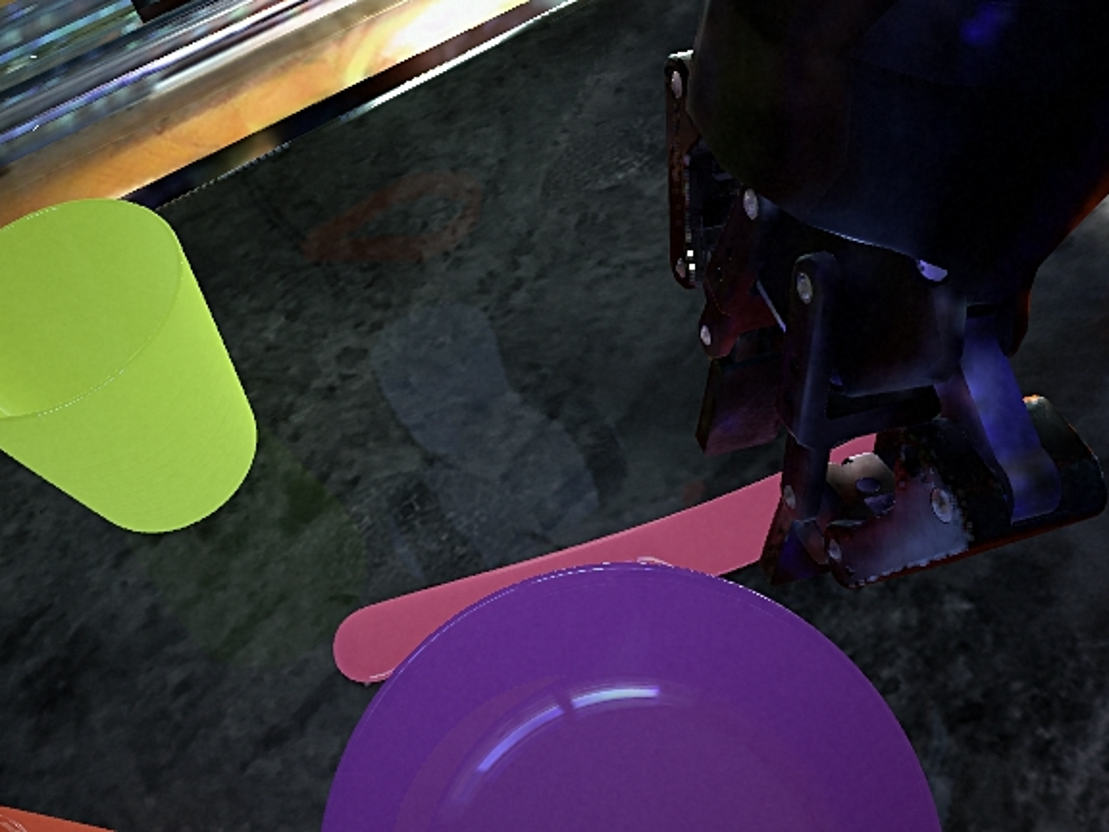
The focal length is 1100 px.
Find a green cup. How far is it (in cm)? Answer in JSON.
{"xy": [74, 297], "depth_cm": 33.9}
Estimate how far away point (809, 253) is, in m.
0.216
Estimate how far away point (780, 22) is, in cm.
15.8
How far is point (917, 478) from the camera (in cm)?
19.0
